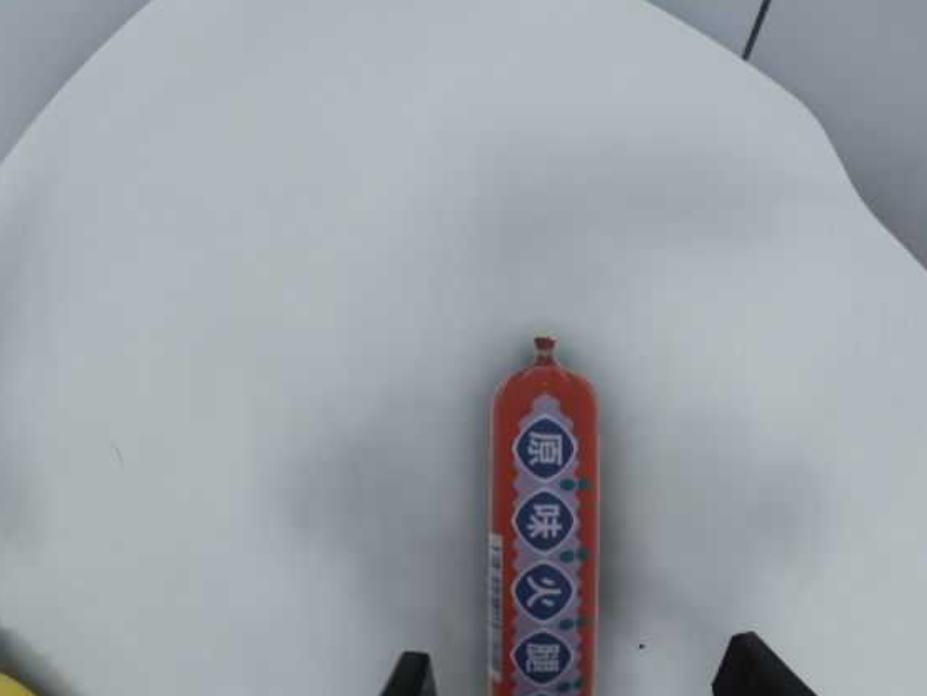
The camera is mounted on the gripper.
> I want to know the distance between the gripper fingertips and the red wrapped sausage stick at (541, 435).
about 58 mm
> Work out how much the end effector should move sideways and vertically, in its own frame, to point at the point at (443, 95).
left by 44 mm, up by 143 mm
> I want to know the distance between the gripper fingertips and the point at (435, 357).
about 98 mm
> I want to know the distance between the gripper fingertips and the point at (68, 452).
about 220 mm
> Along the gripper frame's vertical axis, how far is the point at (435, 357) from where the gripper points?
up by 53 mm
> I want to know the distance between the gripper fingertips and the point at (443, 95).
about 195 mm
